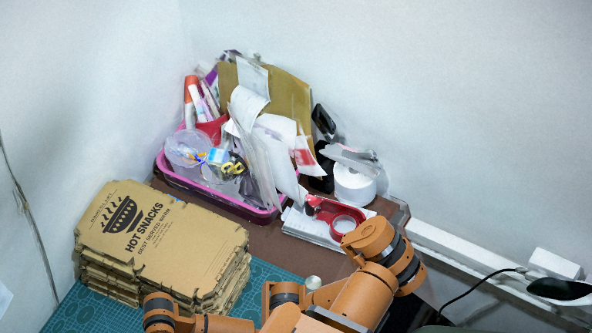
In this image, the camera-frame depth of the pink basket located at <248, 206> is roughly 14.6 feet.
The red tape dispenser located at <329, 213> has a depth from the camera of 14.7 feet.
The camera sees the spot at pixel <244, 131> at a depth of 14.5 feet.
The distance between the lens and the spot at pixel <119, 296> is 14.4 feet.
